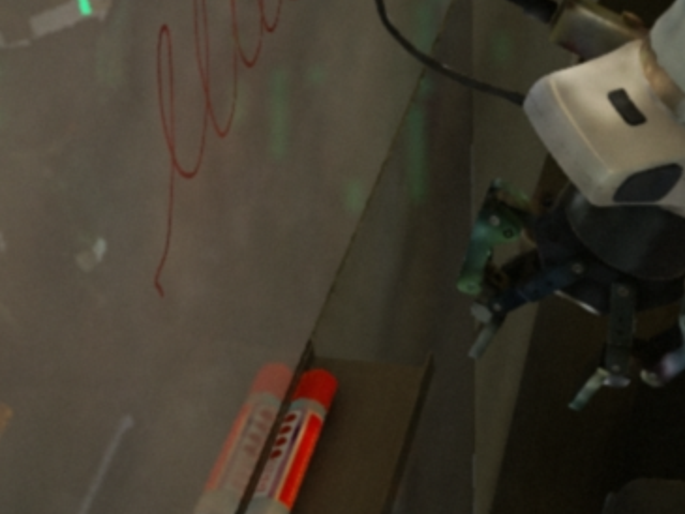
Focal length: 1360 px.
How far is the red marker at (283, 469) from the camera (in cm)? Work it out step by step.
Actual size ≈ 2.2 cm
Edges: (266, 462), (301, 476)
Apparent size = √((301 − 266)² + (476 − 462)²) = 38 px
Depth = focal length × actual size ÷ apparent size = 1360 × 2.2 ÷ 38 = 78.7 cm
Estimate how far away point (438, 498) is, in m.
1.44
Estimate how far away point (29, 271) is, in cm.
47.9
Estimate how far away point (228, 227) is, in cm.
68.3
